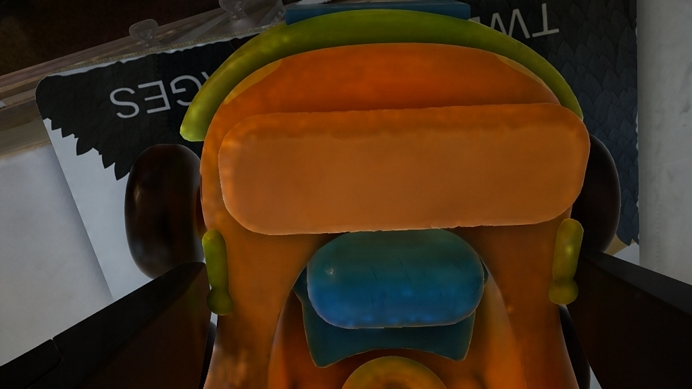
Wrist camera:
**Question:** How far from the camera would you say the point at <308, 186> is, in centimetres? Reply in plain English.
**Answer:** The point at <308, 186> has a depth from the camera of 7.7 centimetres.

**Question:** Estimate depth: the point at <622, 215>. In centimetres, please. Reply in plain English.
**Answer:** In this image, the depth of the point at <622, 215> is roughly 17.8 centimetres.

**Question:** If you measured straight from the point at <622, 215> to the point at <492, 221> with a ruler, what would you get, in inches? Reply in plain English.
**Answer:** The segment joining the point at <622, 215> and the point at <492, 221> has a length of 4.5 inches.

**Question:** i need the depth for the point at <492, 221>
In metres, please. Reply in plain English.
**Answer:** From the viewpoint of this photo, the point at <492, 221> is 0.081 metres away.

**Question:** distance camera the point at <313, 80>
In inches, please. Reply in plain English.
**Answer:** Measured from the camera, the point at <313, 80> is 3.5 inches away.

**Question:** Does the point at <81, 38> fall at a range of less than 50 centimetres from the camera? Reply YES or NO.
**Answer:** NO

